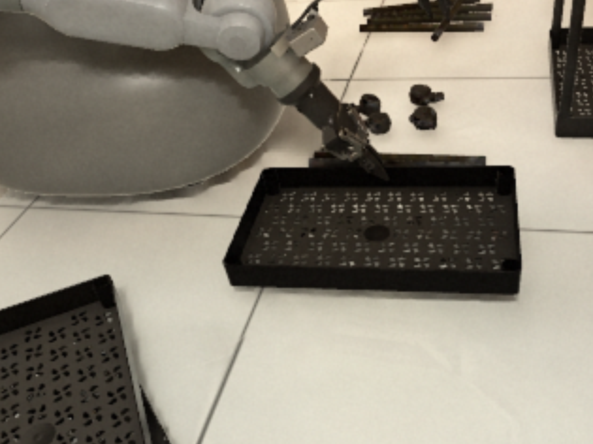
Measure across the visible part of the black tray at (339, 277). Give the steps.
Real span ≈ 37.7 cm
Opposite edges: (235, 230), (519, 230)
Span in the image = 519 - 235 = 284 px
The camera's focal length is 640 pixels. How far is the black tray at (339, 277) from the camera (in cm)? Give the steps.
Distance = focal length × real span / span in the image = 640 × 37.7 / 284 = 85.0 cm
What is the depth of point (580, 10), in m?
0.913
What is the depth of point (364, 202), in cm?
92.0
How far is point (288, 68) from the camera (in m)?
0.812
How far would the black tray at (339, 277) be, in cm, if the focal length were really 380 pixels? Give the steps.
Distance = focal length × real span / span in the image = 380 × 37.7 / 284 = 50.4 cm
